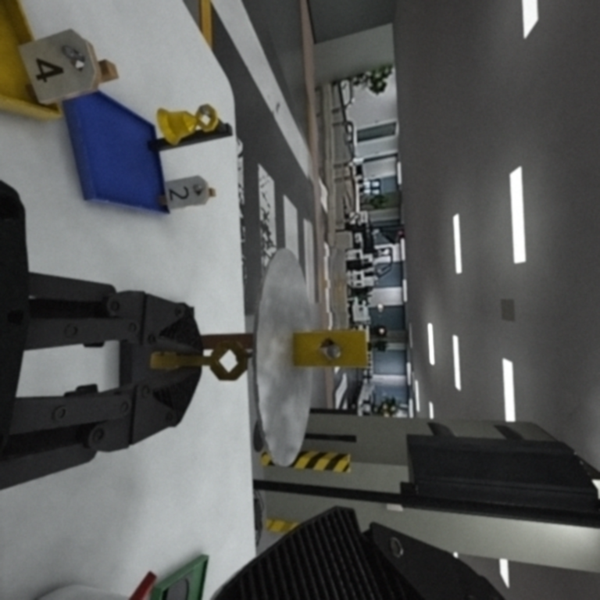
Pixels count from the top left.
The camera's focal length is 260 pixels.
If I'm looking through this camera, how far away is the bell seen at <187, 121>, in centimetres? Close to 30.0 centimetres.
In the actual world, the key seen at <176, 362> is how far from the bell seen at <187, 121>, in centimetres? My estimate is 28.0 centimetres.
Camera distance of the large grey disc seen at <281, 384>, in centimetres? About 18.9 centimetres from the camera.
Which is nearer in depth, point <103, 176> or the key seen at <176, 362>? That's the key seen at <176, 362>.
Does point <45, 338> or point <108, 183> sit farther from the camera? Point <108, 183> lies farther out.
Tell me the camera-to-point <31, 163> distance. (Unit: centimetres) I'd say 23.1 centimetres.
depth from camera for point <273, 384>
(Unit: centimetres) It's about 17.1 centimetres away.
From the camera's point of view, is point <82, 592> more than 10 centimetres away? yes
